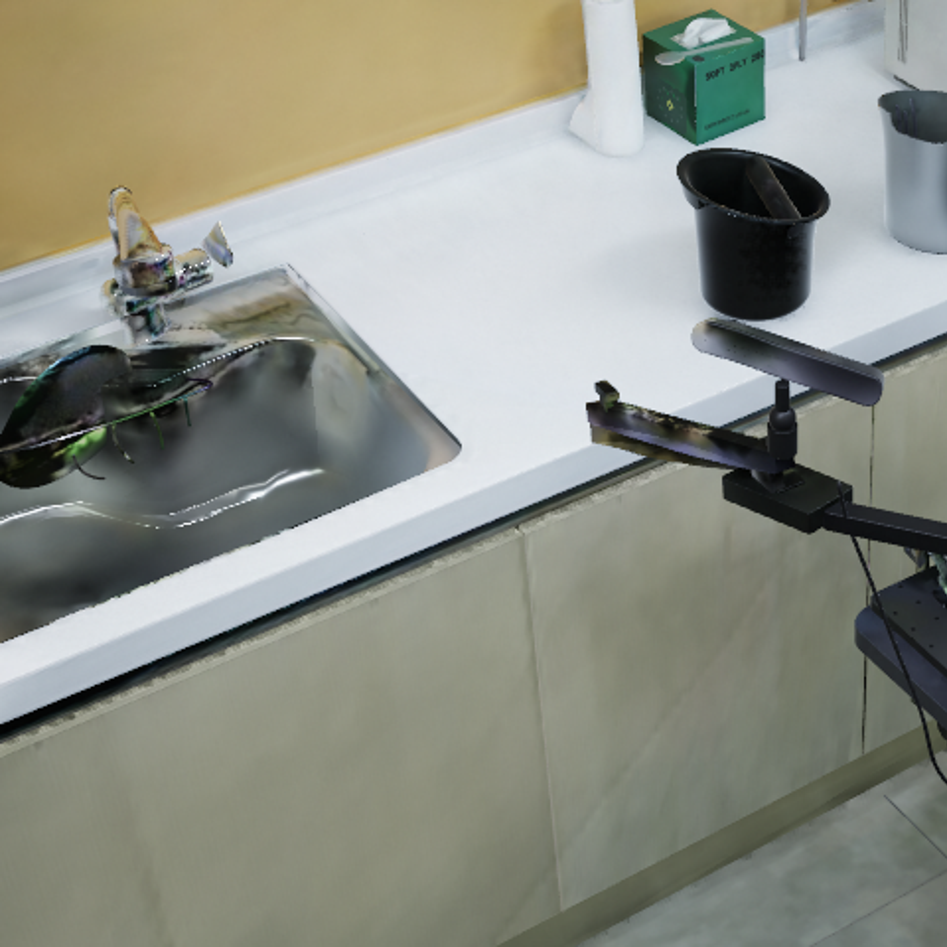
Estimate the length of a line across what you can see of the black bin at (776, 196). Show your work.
Actual size ≈ 19.9 cm
Opposite edges: (753, 152), (753, 321)
Size in the image = 321 − 152 = 169 px
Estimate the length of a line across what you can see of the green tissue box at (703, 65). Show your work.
Actual size ≈ 17.6 cm
Opposite edges: (701, 12), (708, 141)
Size in the image = √((708 − 701)² + (141 − 12)²) = 129 px
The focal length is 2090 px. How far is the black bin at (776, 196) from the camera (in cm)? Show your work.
Depth = focal length × actual size ÷ size in the image = 2090 × 19.9 ÷ 169 = 246.1 cm
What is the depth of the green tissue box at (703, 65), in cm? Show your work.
Depth = focal length × actual size ÷ size in the image = 2090 × 17.6 ÷ 129 = 285.1 cm
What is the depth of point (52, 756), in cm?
201.6
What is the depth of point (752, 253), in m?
2.31
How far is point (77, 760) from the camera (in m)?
2.04
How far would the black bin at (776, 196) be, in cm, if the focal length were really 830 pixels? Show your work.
Depth = focal length × actual size ÷ size in the image = 830 × 19.9 ÷ 169 = 97.7 cm
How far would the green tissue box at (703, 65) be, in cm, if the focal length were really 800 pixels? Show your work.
Depth = focal length × actual size ÷ size in the image = 800 × 17.6 ÷ 129 = 109.1 cm
